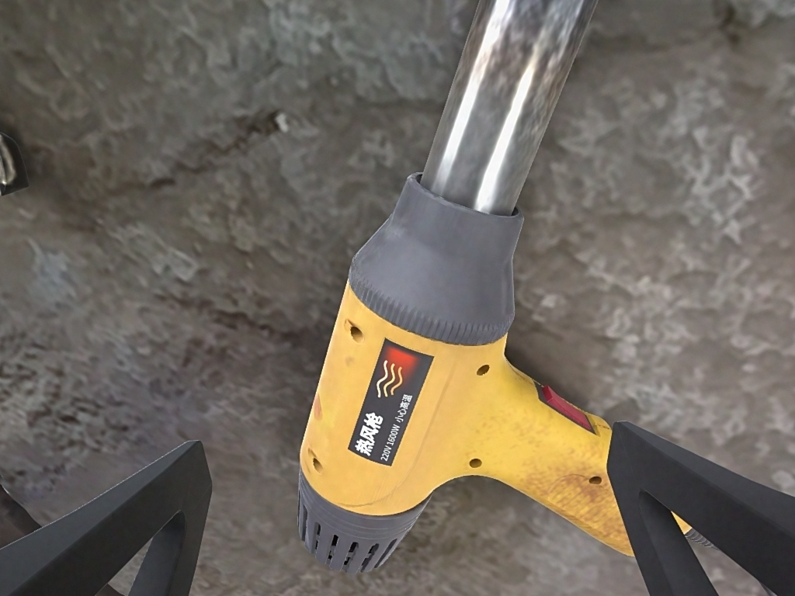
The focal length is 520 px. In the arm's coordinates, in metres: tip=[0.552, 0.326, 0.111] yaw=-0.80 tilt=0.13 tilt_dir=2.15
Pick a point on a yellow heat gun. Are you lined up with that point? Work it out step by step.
Yellow heat gun: at (418, 283)
Going straight down, the gripper lands at: (421, 346)
Offset right in the picture ≈ -0.001 m
Offset up in the picture ≈ 0.019 m
Picture right, in the arm's axes = (cos(yaw), sin(yaw)) = (cos(-0.80), sin(-0.80)) = (0.697, -0.717)
Picture up, in the arm's axes = (-sin(yaw), cos(yaw)) = (0.717, 0.697)
Move = offset right × picture right + offset up × picture up = -0.001 × (0.697, -0.717) + 0.019 × (0.717, 0.697) = (0.013, 0.014) m
Target = tip + move = (0.552, 0.326) + (0.013, 0.014) = (0.565, 0.340) m
Distance to move = √(0.013² + 0.014²) = 0.019 m
Lined up (within 0.02 m)? 0.019 < 0.02, so yes
